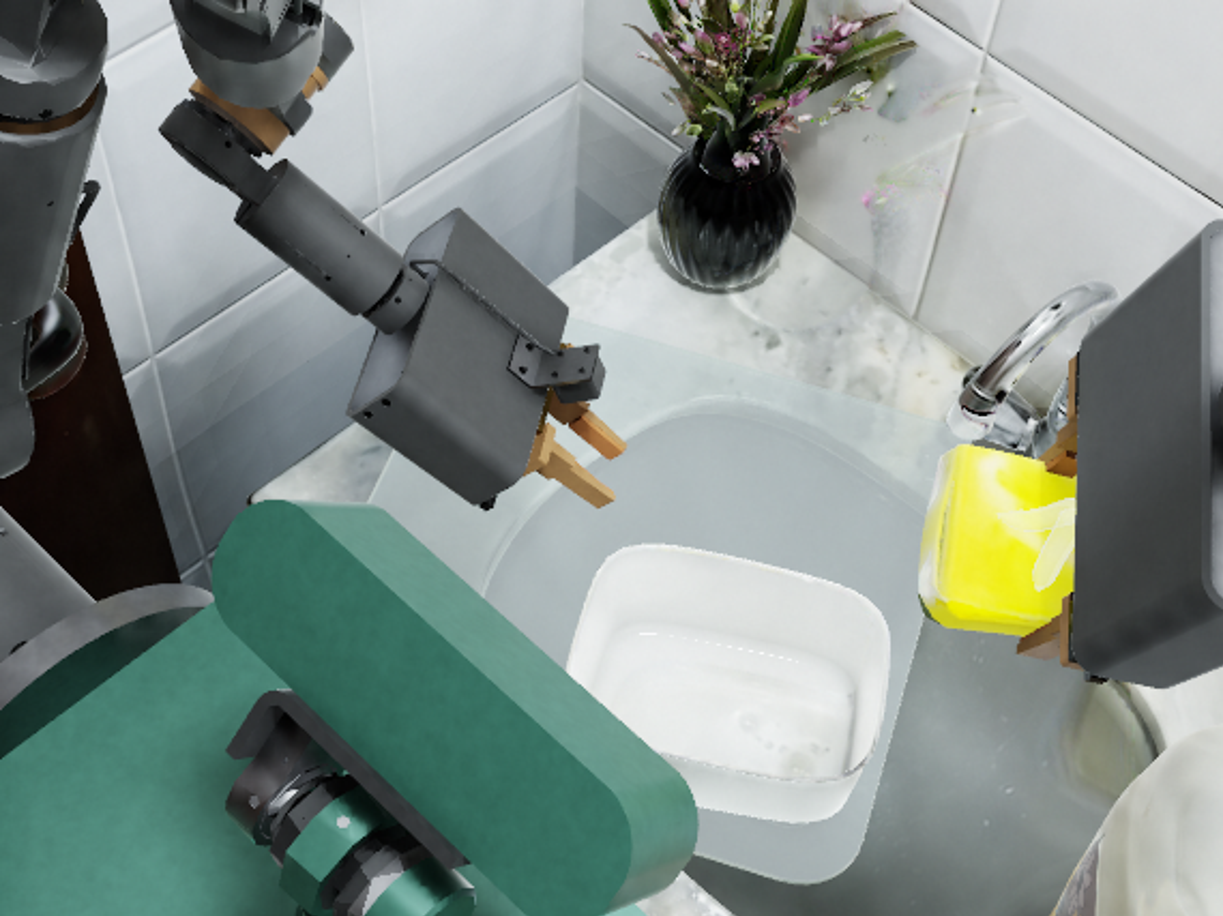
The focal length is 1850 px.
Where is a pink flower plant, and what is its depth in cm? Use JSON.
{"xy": [728, 237], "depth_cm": 127.6}
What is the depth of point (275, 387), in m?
1.426
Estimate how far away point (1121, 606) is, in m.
0.632
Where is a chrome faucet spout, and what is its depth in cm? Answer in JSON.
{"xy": [1000, 372], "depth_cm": 107.2}
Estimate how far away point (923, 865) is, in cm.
127.0
